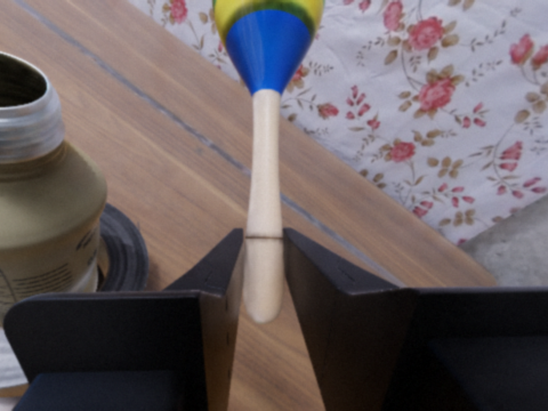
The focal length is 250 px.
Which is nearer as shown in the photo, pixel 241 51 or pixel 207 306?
pixel 207 306

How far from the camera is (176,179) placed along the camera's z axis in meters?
0.317

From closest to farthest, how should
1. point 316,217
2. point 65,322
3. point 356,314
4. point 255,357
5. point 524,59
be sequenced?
point 65,322 < point 356,314 < point 255,357 < point 316,217 < point 524,59

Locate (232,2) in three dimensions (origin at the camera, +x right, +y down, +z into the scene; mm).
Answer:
(-19, -85, 104)

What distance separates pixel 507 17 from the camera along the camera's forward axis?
447 millimetres

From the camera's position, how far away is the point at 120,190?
26.5 centimetres

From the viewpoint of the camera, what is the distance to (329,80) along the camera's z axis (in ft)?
1.837

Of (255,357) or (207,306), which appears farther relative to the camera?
(255,357)

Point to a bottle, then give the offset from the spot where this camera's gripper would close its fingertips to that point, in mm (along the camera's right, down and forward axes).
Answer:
(27, 214), offset (-84, -12, -28)

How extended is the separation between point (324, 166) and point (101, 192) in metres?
0.487

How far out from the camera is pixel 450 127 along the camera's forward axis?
1.800ft

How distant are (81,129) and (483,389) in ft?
1.260

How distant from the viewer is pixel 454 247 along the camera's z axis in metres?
0.631

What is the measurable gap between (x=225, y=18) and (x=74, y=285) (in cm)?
16.5

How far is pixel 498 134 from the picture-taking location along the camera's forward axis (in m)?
0.535

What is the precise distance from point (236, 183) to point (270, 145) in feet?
0.895

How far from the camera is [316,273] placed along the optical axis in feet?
0.239

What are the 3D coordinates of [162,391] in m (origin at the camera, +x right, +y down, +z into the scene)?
(-0.017, 0.028, 0.036)
